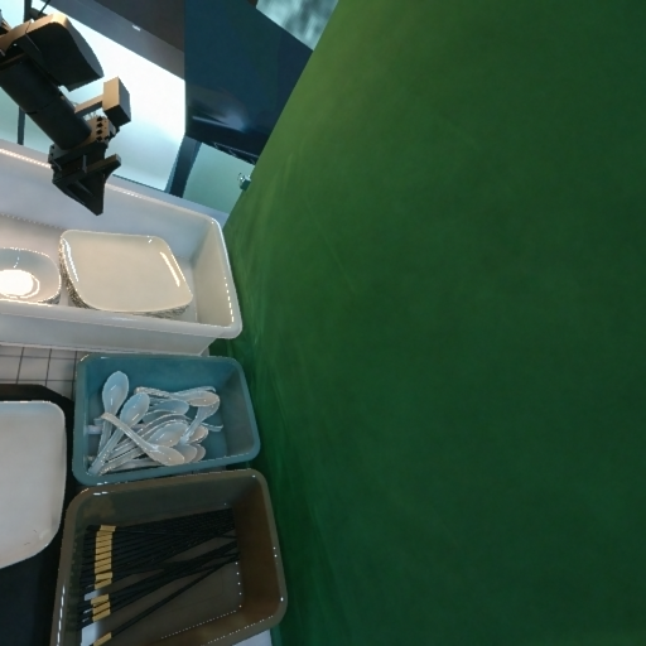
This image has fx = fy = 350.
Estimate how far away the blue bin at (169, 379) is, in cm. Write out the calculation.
Actual span: about 22.6 cm
Edge pixels: (165, 354), (165, 475)
Span in the image = 475 - 354 = 121 px
Distance = focal length * actual span / span in the image = 350 * 22.6 / 121 = 65.4 cm
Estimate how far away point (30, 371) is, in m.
0.629
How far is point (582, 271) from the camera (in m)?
0.325
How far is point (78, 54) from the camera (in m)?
0.442
